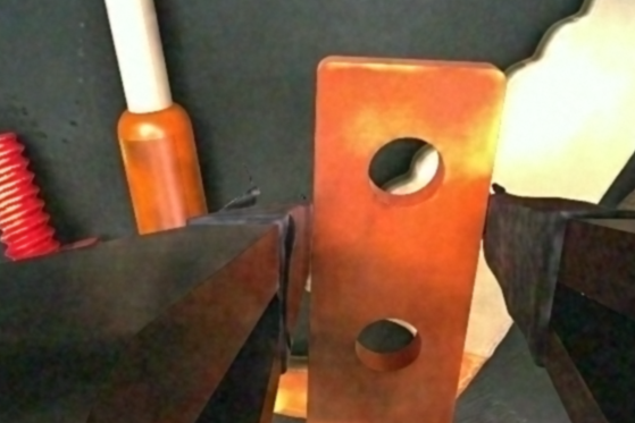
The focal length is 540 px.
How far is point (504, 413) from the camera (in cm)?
20.5
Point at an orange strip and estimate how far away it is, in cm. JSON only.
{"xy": [349, 394], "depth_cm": 10.8}
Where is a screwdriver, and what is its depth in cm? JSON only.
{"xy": [170, 201], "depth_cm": 14.5}
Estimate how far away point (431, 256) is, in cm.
9.6
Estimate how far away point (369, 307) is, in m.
0.100
